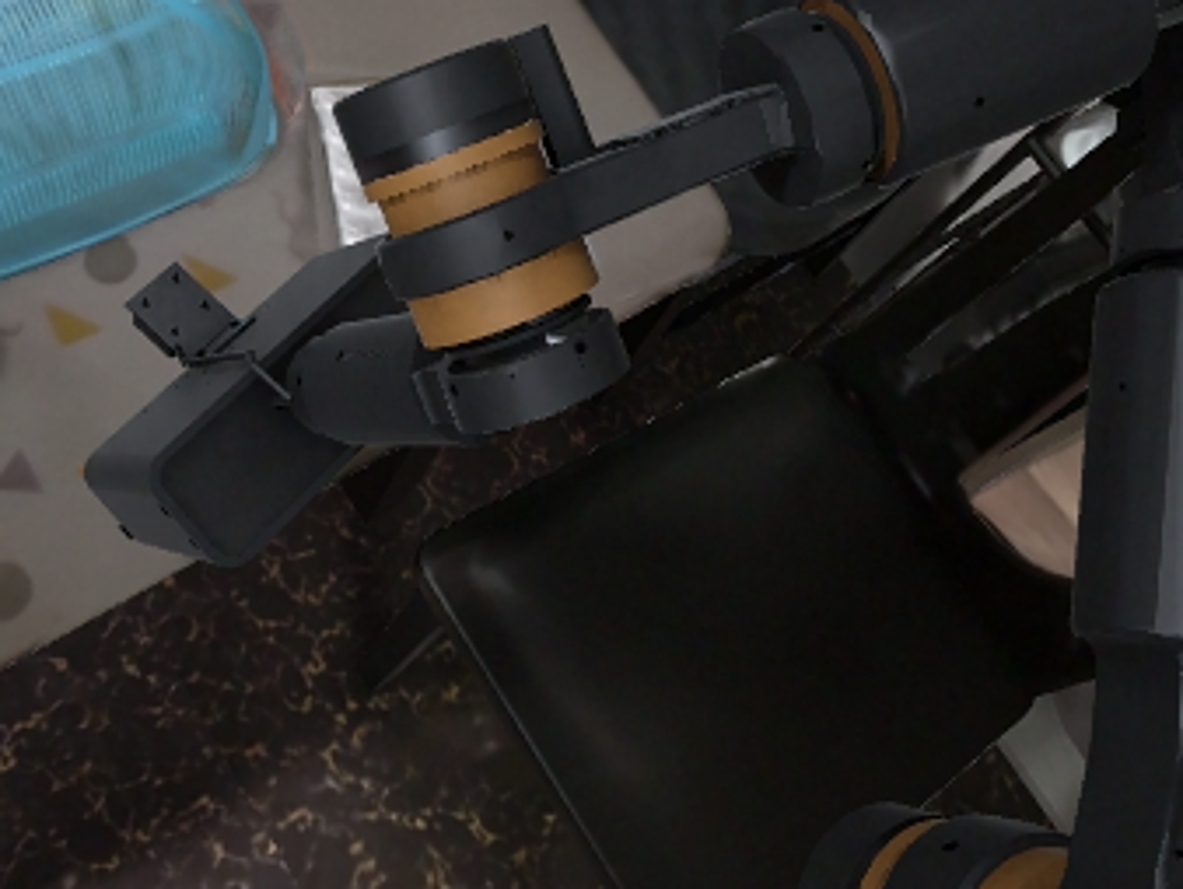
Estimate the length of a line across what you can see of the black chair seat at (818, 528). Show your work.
True span ~ 38.2 cm
Edges: (729, 378), (962, 772)
Apparent span = sqrt((962 - 729)**2 + (772 - 378)**2) = 458 px
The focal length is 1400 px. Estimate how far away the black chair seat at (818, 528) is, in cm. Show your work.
Distance = focal length * true span / apparent span = 1400 * 38.2 / 458 = 116.8 cm
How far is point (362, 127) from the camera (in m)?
0.357
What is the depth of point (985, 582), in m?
1.204
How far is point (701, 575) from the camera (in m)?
1.175
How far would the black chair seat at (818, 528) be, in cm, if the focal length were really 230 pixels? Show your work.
Distance = focal length * true span / apparent span = 230 * 38.2 / 458 = 19.2 cm
